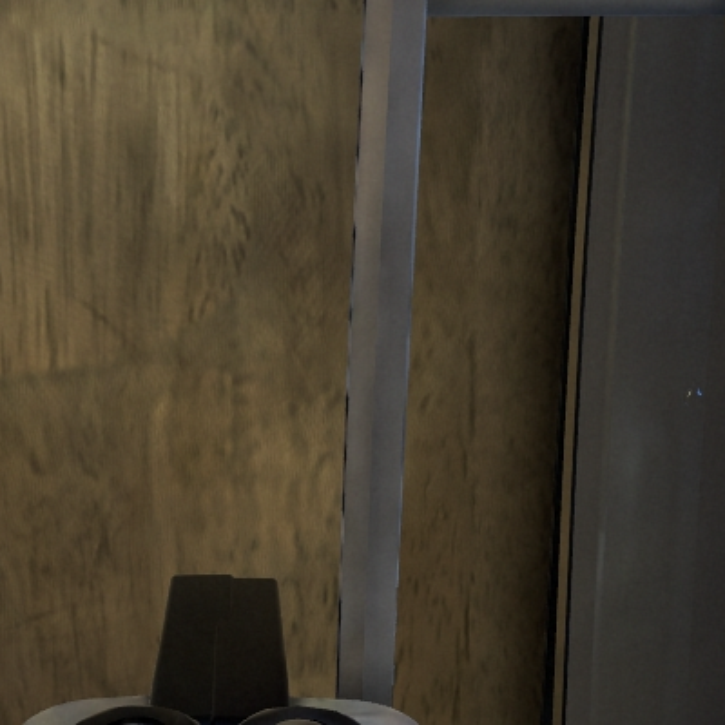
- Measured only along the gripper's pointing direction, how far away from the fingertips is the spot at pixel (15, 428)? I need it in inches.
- 5.4 in
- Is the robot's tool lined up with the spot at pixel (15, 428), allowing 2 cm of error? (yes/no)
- no
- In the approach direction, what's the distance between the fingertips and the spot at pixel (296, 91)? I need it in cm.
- 15.9 cm
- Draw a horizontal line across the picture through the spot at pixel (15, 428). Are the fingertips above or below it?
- below
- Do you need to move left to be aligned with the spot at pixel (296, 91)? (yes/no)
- no
